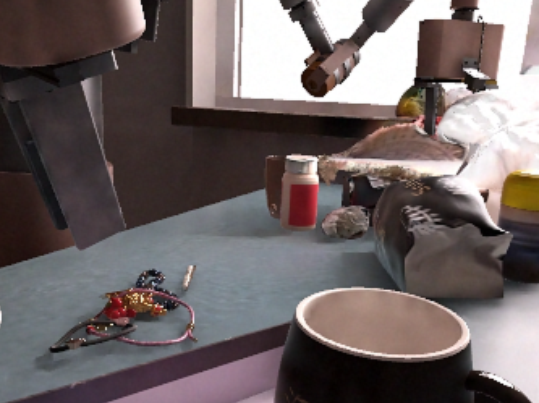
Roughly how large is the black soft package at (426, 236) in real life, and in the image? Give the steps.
Real span ≈ 13.8 cm
Edge pixels: (374, 236), (513, 236)
Apparent span = 513 - 374 = 139 px
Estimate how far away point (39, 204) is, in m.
0.607
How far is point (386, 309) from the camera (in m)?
0.253
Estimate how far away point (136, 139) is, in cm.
138.6
